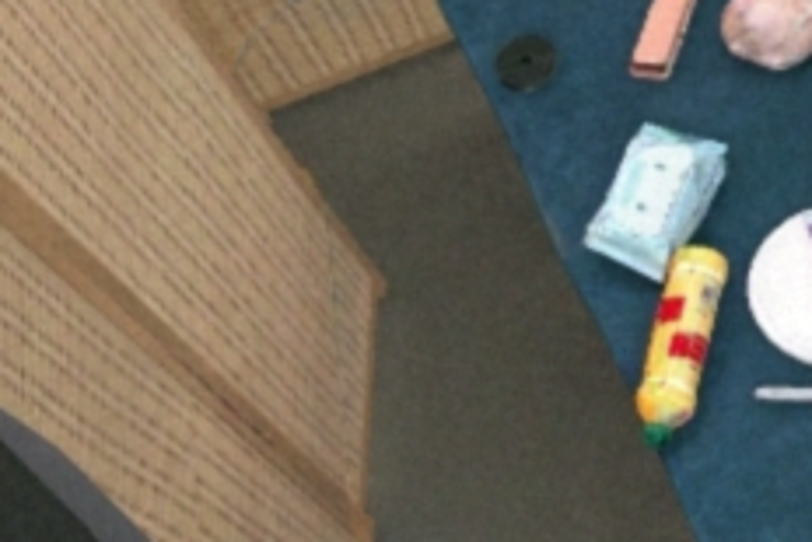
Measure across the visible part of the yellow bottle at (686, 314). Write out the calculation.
Real size ≈ 21.0 cm
Edges: (660, 422), (703, 248)
Size in pixels = sqrt((703 - 660)^2 + (422 - 248)^2) = 179 px
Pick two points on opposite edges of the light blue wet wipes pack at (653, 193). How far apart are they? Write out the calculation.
Real size ≈ 11.1 cm
Edges: (616, 174), (702, 218)
Size in pixels = sqrt((702 - 616)^2 + (218 - 174)^2) = 97 px
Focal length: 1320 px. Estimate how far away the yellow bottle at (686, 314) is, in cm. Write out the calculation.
Depth = focal length * real size / size in pixels = 1320 * 21.0 / 179 = 154.9 cm
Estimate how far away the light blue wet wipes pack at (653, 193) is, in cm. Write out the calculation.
Depth = focal length * real size / size in pixels = 1320 * 11.1 / 97 = 151.1 cm
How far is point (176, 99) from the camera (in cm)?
181.8
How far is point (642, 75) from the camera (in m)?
1.697
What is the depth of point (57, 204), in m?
1.486
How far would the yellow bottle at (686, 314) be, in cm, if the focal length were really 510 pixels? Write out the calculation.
Depth = focal length * real size / size in pixels = 510 * 21.0 / 179 = 59.8 cm
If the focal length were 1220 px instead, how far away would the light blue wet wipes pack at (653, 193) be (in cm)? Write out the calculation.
Depth = focal length * real size / size in pixels = 1220 * 11.1 / 97 = 139.6 cm
